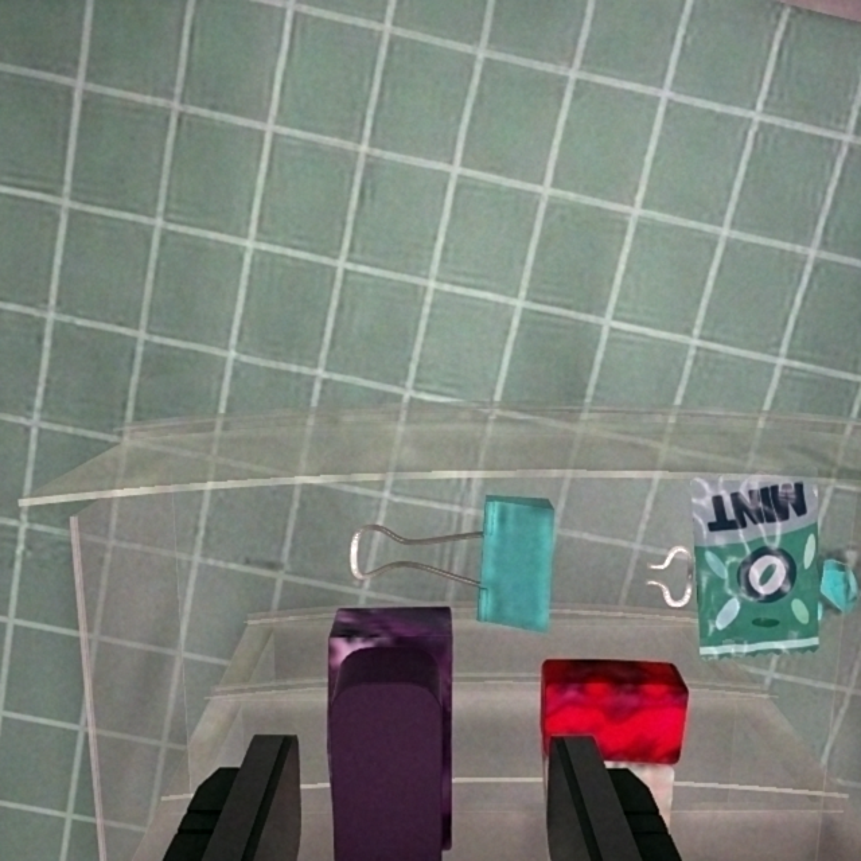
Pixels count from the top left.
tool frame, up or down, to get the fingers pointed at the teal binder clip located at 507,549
Up.
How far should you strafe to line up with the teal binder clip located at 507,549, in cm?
Right 2.2 centimeters.
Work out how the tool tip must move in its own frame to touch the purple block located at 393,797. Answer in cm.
Left 0.8 centimeters; down 3.8 centimeters; forward 5.4 centimeters.
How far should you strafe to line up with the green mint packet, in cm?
Right 8.9 centimeters.
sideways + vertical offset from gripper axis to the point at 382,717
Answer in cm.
Left 1.0 centimeters; down 1.7 centimeters.
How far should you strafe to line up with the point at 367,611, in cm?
Left 1.6 centimeters.
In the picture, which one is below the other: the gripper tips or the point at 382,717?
The gripper tips.
